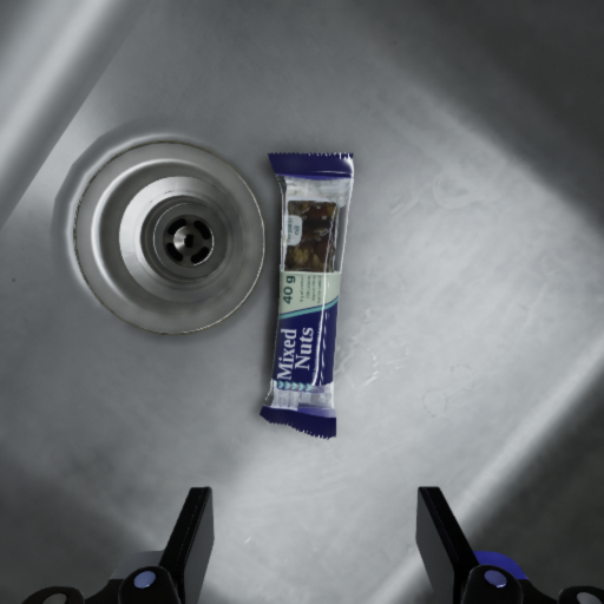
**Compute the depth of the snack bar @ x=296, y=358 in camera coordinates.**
250 millimetres

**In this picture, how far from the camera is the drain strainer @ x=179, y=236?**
313 millimetres

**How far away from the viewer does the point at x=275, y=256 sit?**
262 millimetres

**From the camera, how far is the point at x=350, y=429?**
274 millimetres

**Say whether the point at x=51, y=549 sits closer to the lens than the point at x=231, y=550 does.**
yes

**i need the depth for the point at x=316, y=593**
286 millimetres

